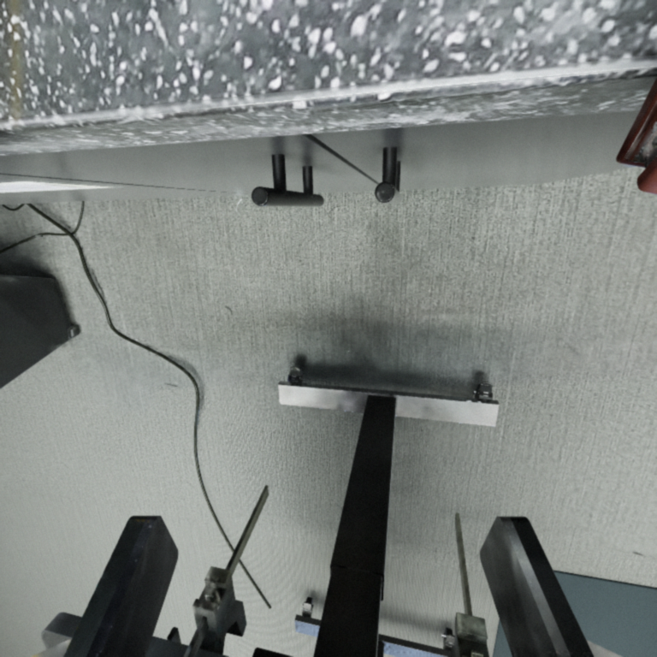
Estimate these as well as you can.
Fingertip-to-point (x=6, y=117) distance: 14.3 cm.
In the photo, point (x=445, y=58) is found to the right of the gripper.
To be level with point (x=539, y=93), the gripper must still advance 3.6 cm.
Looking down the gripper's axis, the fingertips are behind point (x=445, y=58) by 3.4 cm.
